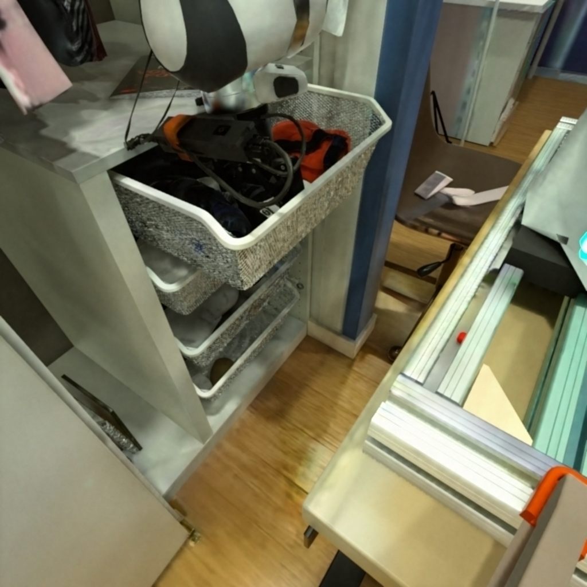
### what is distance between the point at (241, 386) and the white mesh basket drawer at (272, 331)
~19 cm.

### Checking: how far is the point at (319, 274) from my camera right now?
~113 cm.

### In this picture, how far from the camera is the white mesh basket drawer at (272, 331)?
~116 cm.

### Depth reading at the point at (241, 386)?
~113 cm.

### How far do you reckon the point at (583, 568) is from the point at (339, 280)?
~94 cm.

